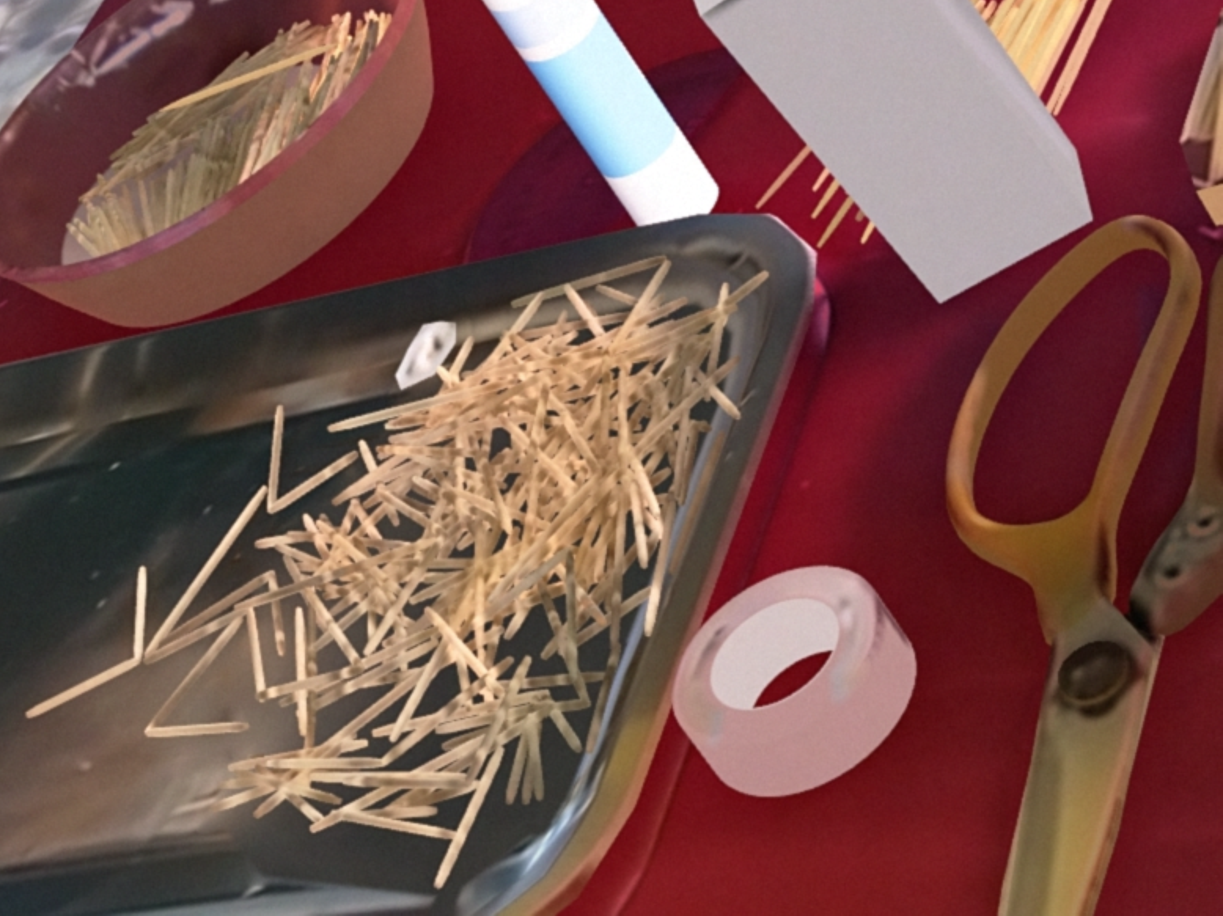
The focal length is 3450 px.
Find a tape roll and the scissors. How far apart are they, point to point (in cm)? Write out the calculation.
Tape roll: pixel (734, 643), depth ~ 66.2 cm
Scissors: pixel (1096, 712), depth ~ 60.5 cm
Offset in the image plane ~ 5.8 cm
Depth offset = 66.2 - 60.5 = 5.7 cm
Straight-line distance = sqrt(offset in the image plane**2 + depth offset**2) = sqrt(5.8**2 + 5.7**2) = 8.1 cm
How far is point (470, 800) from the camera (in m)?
0.689
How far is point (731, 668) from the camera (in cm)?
66.2
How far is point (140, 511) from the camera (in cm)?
84.5
